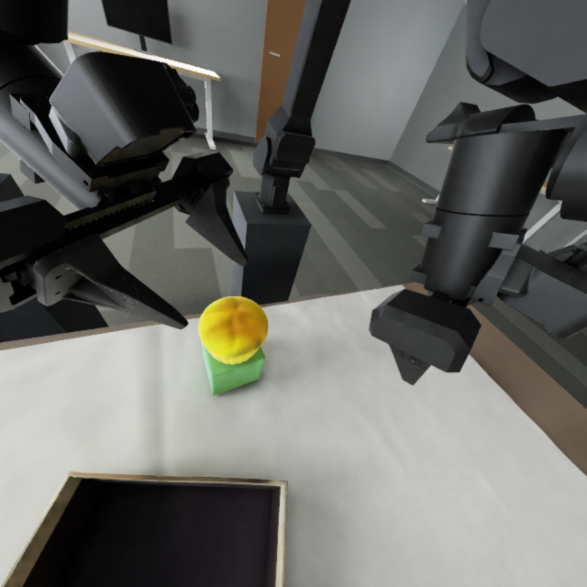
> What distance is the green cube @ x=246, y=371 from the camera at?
The depth of the green cube @ x=246, y=371 is 25.2cm.
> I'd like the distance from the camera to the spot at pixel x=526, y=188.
The spot at pixel x=526, y=188 lies at roughly 13.6cm from the camera.
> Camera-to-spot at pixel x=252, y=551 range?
The spot at pixel x=252, y=551 has a depth from the camera of 18.8cm.
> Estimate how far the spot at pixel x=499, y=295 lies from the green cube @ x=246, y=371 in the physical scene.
The real-world distance between the green cube @ x=246, y=371 and the spot at pixel x=499, y=295 is approximately 24.1cm.
